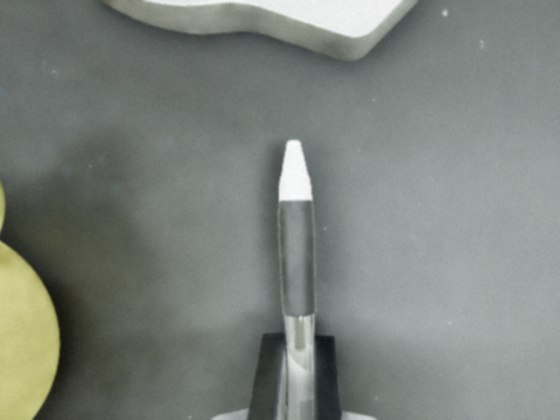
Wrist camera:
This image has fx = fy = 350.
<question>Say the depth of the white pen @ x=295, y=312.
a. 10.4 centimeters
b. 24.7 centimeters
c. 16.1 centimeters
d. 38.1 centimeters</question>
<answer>a</answer>
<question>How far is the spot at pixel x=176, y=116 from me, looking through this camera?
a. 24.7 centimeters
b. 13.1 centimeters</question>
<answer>b</answer>
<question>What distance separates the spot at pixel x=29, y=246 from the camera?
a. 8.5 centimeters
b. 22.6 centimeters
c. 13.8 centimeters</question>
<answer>c</answer>
